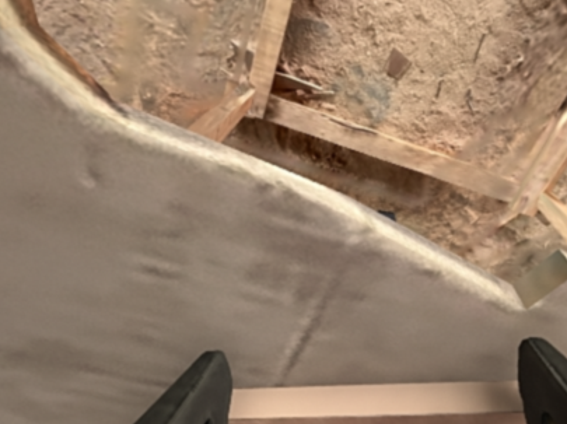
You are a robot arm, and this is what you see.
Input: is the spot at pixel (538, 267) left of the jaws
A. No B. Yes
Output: A
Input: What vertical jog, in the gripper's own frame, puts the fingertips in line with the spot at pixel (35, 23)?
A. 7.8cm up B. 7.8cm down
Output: A
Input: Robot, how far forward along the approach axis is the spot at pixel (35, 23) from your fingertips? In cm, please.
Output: 1.4cm.
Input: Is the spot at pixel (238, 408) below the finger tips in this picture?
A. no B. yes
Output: B
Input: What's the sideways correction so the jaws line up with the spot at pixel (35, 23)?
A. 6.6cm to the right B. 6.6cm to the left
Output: B
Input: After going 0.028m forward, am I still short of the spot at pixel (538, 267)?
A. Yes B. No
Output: B
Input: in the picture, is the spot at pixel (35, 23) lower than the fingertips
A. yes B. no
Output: B
